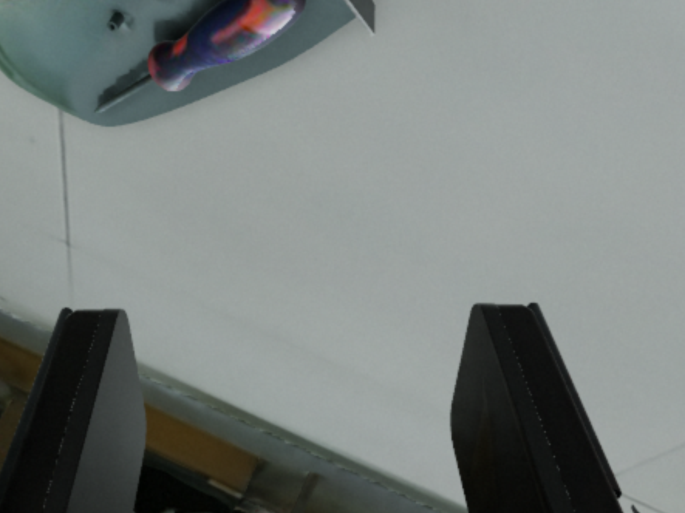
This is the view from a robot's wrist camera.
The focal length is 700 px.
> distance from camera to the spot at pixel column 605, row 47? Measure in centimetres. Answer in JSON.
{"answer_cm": 38.8}
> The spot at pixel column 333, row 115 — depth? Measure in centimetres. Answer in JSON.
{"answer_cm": 47.7}
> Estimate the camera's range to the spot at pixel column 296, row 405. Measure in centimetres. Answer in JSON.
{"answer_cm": 82.4}
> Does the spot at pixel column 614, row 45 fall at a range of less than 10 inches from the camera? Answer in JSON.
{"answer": false}
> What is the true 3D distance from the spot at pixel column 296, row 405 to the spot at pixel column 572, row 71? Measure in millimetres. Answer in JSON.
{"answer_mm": 536}
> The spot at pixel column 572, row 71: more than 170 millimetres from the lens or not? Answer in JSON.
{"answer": true}
